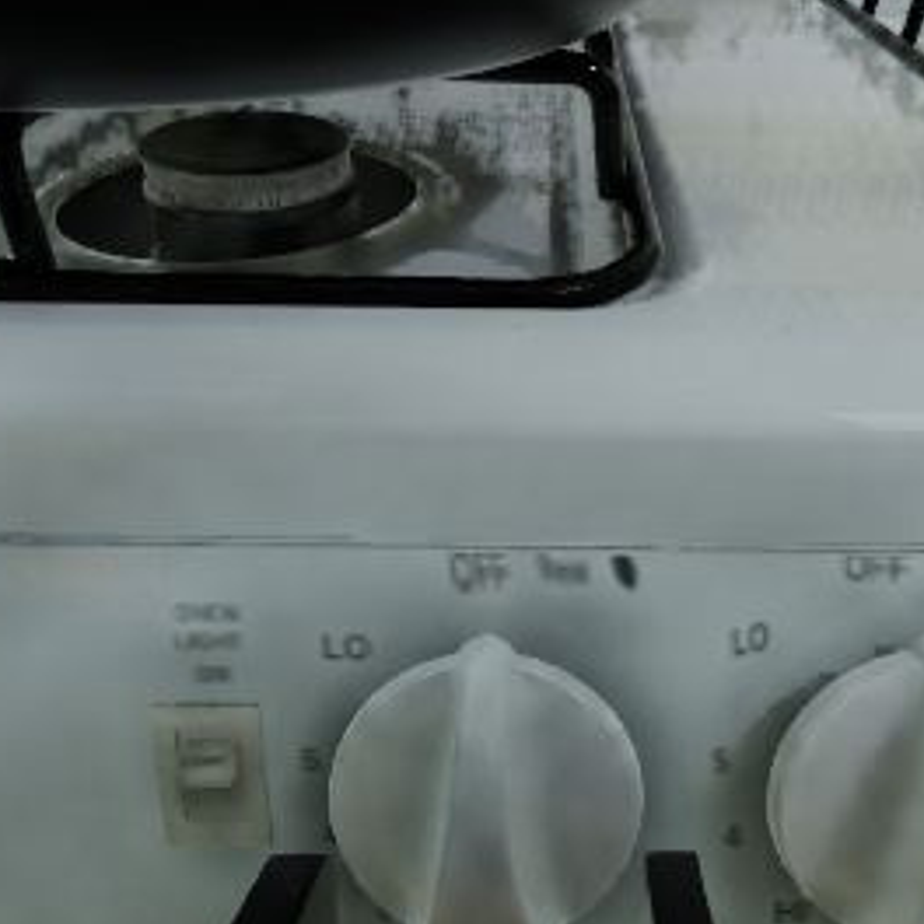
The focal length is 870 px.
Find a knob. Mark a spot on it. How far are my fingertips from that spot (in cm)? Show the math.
Where the fingertips would meet: at (489, 911), depth ≈ 11.4 cm
Knob: at (467, 757), depth ≈ 12.1 cm
Ahead = object depth − fingertip depth = 12.1 − 11.4 = 0.7 cm
Right of the fingertips ≈ -0.4 cm
Down from the fingertips ≈ -1.8 cm
Distance = √(ahead² + right² + down²) = √(0.7² + (-0.4)² + (-1.8)²) = 2.0 cm
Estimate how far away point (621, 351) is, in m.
0.142
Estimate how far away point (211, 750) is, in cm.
14.2
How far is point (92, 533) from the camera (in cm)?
14.2
